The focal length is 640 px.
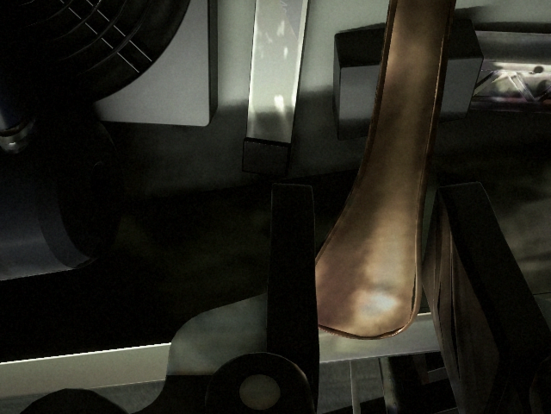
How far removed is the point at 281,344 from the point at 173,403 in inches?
0.57

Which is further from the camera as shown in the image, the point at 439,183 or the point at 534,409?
the point at 439,183

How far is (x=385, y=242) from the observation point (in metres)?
0.112

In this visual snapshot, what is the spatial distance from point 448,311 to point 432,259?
0.048 feet

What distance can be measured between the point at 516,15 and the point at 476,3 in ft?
0.045

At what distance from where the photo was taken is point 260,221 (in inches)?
8.89

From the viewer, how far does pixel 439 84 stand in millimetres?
89

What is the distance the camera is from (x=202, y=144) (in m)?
0.229

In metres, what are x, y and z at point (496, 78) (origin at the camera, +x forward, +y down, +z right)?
(0.201, -0.040, 0.069)

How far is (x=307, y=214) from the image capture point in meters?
0.099

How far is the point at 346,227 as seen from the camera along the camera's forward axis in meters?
0.110

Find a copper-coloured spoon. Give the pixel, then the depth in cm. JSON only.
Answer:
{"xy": [359, 283], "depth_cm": 11.9}

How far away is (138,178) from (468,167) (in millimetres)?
121

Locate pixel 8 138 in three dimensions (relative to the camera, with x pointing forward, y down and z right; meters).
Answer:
(0.181, -0.019, -0.076)

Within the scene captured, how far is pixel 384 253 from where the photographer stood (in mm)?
113

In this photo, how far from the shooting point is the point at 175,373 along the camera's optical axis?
3.13 inches

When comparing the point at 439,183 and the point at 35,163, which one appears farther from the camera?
the point at 439,183

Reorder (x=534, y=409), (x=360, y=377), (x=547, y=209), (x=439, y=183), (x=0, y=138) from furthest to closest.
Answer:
(x=360, y=377), (x=439, y=183), (x=547, y=209), (x=0, y=138), (x=534, y=409)
